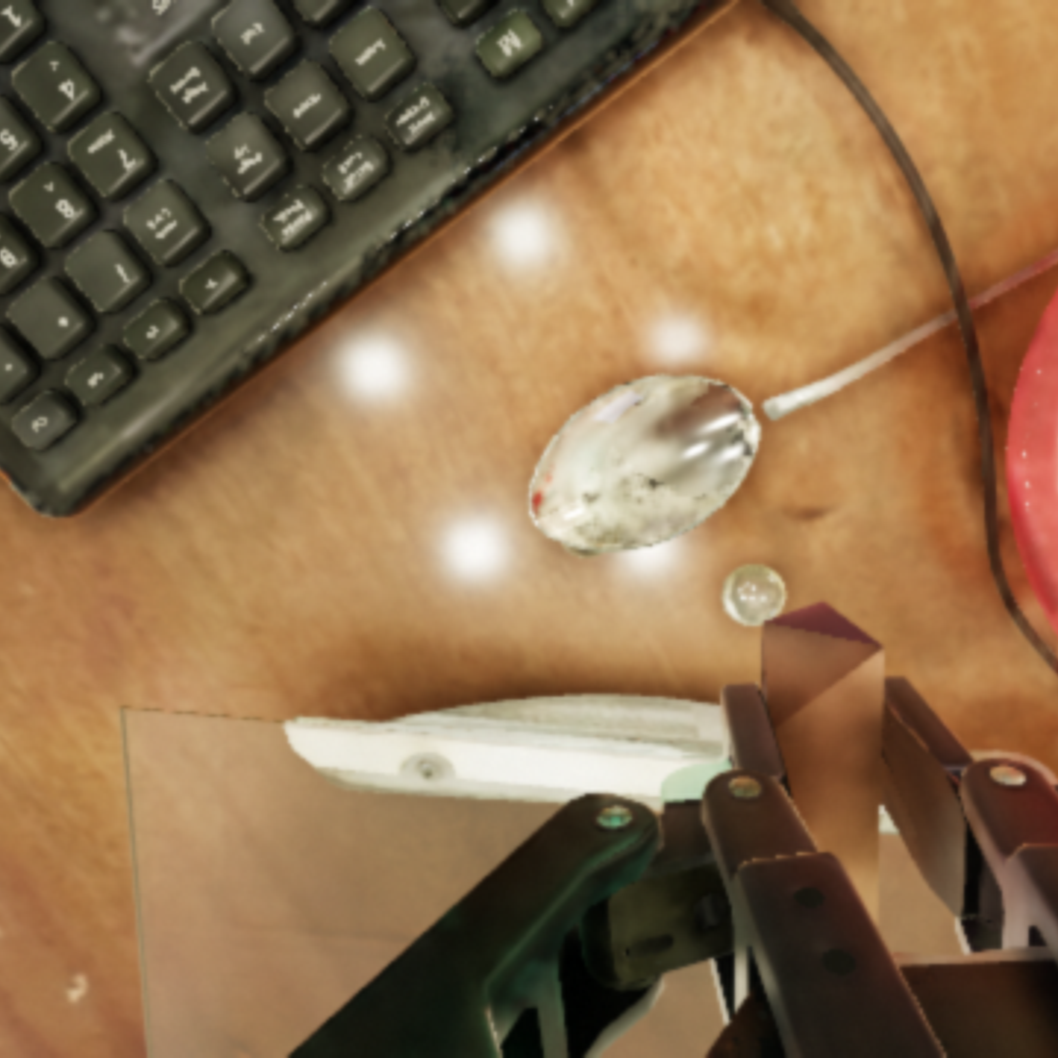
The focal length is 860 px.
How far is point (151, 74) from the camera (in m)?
0.199
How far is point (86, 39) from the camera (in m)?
0.202
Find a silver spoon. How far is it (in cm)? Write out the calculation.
Location: (636, 448)
Endpoints: (564, 543), (722, 385)
Apparent span = √((722 − 564)² + (543 − 385)²) = 223 px
True span ≈ 6.1 cm
Depth = focal length × true span / apparent span = 860 × 6.1 / 223 = 23.5 cm
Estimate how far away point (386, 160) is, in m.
0.203
